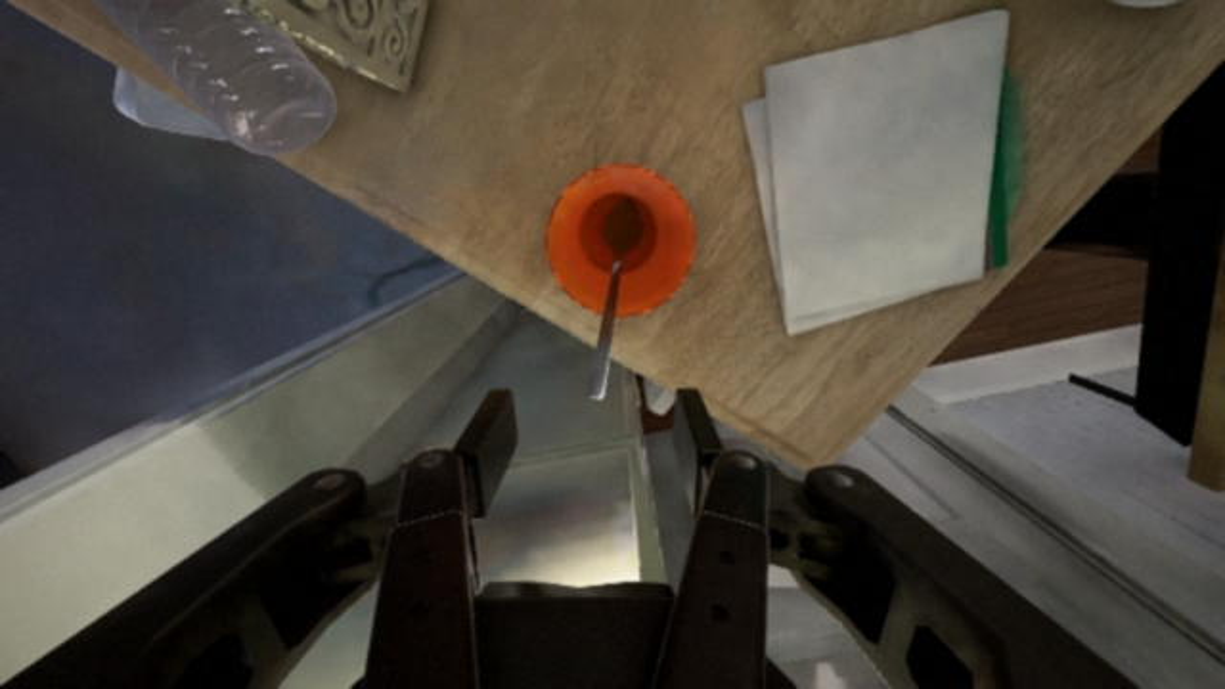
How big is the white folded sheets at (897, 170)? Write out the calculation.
Actual size: about 17.4 cm
Edge pixels: (866, 44), (928, 292)
Apparent size = sqrt((928 - 866)^2 + (292 - 44)^2) = 256 px
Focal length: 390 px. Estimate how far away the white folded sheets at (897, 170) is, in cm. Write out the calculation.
Depth = focal length * actual size / apparent size = 390 * 17.4 / 256 = 26.5 cm
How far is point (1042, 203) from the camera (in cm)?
27.6
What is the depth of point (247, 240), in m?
1.13
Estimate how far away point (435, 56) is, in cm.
24.4
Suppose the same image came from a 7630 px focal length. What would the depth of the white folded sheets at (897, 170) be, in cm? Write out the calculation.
Depth = focal length * actual size / apparent size = 7630 * 17.4 / 256 = 518.6 cm
